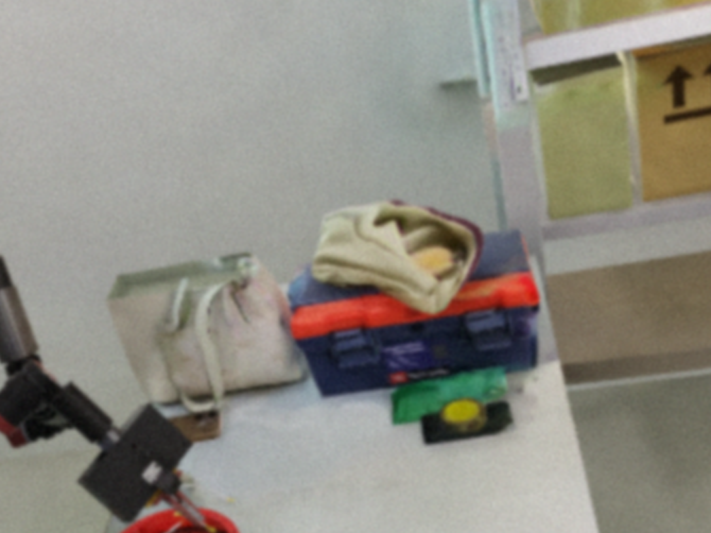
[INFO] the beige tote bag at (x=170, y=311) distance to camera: 1.6 m.
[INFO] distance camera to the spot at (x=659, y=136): 1.9 m.
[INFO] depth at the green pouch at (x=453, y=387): 1.6 m.
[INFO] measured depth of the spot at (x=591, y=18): 1.7 m.
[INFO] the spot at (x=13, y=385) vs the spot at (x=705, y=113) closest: The spot at (x=13, y=385).
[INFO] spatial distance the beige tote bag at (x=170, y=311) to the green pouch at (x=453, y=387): 0.5 m.
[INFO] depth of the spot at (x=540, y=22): 1.8 m.
